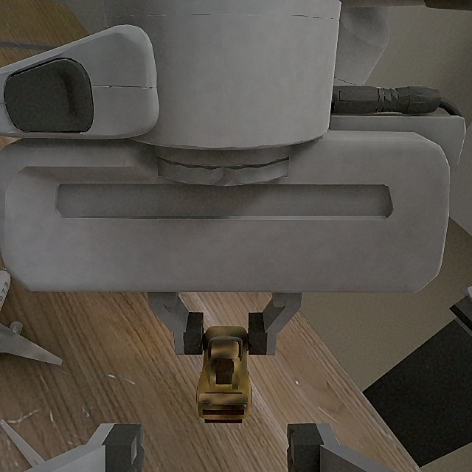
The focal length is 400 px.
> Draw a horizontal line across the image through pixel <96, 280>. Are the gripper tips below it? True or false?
True.
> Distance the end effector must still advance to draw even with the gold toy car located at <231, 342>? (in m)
0.059 meters.
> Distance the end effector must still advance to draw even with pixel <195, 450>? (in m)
0.177 meters.
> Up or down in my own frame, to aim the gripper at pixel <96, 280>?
Up.
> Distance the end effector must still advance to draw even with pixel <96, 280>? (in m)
0.040 meters.
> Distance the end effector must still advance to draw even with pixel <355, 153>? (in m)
0.015 meters.
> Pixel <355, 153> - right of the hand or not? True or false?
True.
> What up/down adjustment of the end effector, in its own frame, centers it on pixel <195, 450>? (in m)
Down 0.100 meters.
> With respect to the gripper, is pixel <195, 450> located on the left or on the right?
Left.
